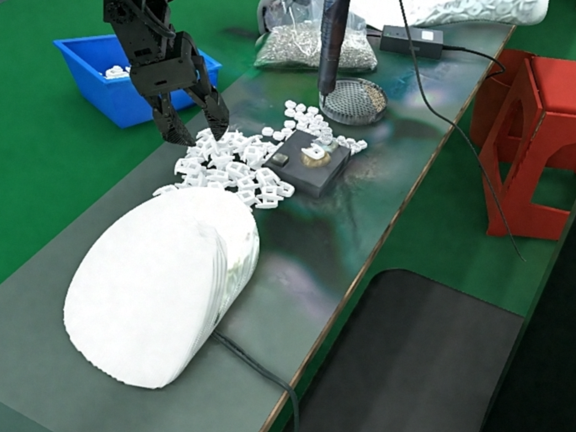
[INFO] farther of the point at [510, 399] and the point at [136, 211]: point at [510, 399]
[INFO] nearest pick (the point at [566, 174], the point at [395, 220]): point at [395, 220]
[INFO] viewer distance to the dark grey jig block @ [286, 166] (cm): 102.2
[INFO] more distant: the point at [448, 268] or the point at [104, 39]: point at [448, 268]
